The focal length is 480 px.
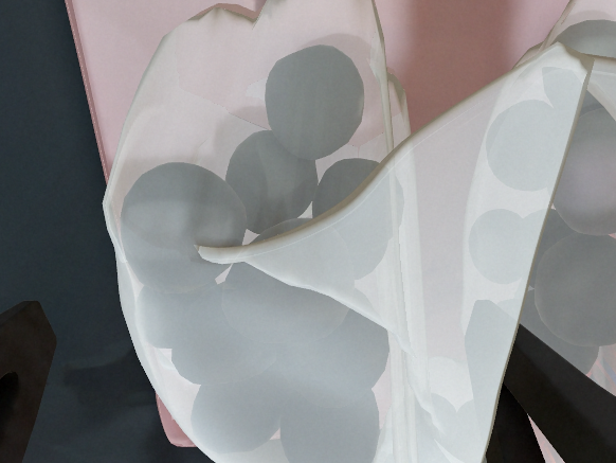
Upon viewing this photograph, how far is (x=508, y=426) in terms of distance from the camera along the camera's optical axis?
93 mm

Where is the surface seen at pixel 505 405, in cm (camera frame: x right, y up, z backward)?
(3.9, -3.4, -9.5)

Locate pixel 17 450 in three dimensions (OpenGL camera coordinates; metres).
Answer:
(-0.059, -0.044, -0.097)

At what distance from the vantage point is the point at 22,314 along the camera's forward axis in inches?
3.88

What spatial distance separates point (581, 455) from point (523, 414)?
2.9 cm

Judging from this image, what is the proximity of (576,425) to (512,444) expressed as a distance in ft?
0.092

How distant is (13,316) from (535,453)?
105 millimetres

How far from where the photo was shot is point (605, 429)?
0.063 metres

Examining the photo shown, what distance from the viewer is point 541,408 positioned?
77 mm

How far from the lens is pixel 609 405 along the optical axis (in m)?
0.068

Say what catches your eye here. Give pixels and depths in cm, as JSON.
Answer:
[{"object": "filled bag", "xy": [236, 272], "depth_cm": 7.3}]

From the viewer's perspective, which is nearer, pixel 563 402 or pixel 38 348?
pixel 563 402

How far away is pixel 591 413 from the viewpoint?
66 millimetres

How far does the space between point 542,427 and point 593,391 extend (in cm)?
1.0

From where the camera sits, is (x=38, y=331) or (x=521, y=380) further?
(x=38, y=331)

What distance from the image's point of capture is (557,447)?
0.237ft

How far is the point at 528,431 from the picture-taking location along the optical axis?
93mm
